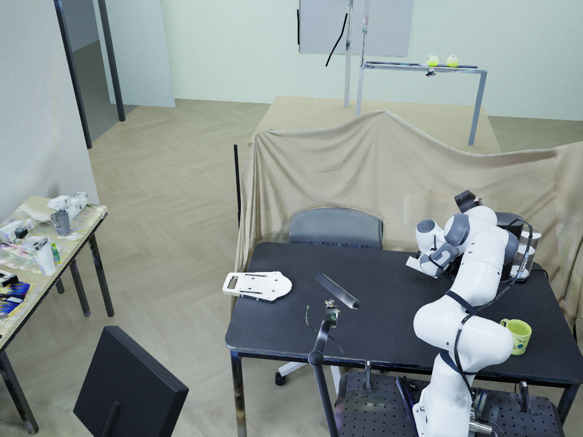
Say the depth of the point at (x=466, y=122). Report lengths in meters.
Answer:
3.66 m.
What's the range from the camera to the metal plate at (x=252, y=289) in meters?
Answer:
2.16 m.
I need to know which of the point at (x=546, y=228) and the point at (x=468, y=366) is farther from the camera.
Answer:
The point at (x=546, y=228).
